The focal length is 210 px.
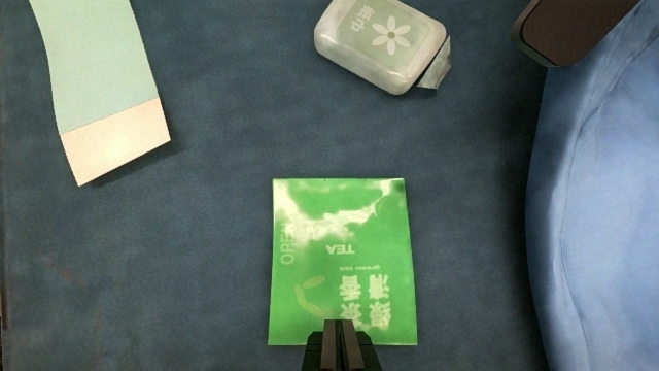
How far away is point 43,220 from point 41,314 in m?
0.058

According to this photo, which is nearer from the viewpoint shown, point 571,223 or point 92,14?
point 571,223

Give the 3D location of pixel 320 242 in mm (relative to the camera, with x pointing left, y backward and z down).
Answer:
(5, -129, 34)

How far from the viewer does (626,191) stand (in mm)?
121

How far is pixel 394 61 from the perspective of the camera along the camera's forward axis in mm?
136

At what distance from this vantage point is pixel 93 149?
13.9 centimetres

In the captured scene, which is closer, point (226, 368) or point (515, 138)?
point (226, 368)

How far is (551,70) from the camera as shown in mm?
125

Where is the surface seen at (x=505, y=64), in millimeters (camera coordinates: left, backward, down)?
(-127, -156, -88)

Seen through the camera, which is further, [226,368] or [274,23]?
[274,23]

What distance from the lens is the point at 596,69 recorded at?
0.104m

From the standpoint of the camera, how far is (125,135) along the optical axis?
0.460 ft

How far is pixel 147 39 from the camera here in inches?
6.24

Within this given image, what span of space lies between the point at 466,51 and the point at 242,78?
0.165 metres

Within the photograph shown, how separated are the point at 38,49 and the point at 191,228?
0.178 m

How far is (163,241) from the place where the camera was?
138mm
